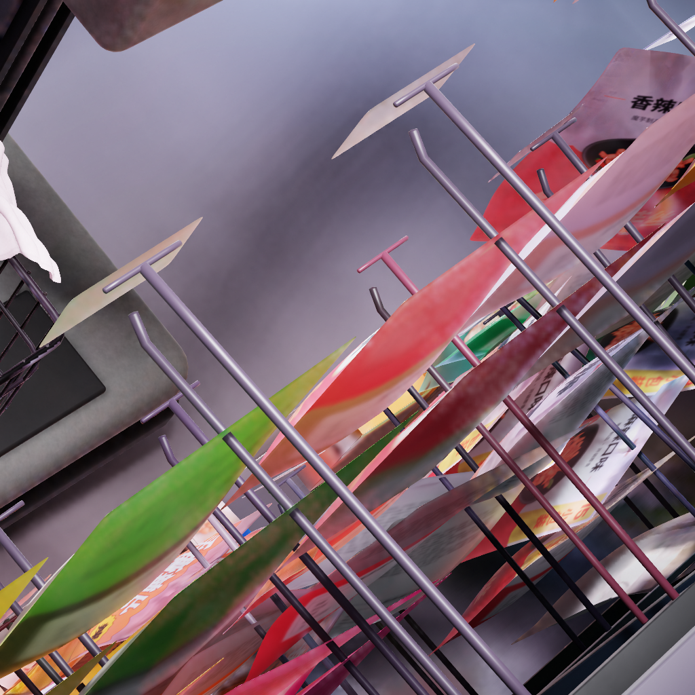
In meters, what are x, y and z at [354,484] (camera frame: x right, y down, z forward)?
(0.004, 0.071, 1.356)

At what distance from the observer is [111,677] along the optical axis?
119.0 cm

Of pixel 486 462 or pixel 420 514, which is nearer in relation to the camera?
pixel 420 514

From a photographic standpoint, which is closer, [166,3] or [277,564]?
[277,564]

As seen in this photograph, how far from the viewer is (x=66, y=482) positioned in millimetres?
3011

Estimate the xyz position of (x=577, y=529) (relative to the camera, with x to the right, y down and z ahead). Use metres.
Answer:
(0.182, 0.144, 2.066)

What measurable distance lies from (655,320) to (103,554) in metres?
0.643

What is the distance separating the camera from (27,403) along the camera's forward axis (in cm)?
291.0

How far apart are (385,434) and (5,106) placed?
0.633 metres

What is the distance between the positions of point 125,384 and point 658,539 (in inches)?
40.08

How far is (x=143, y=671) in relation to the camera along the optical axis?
1214 mm

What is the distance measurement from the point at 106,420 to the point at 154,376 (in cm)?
8.5

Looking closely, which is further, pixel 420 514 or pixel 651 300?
pixel 651 300

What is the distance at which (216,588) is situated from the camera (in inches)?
46.24

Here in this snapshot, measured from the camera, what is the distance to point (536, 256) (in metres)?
1.464

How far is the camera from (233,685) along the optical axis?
204.5 centimetres

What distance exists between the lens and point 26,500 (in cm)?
296.7
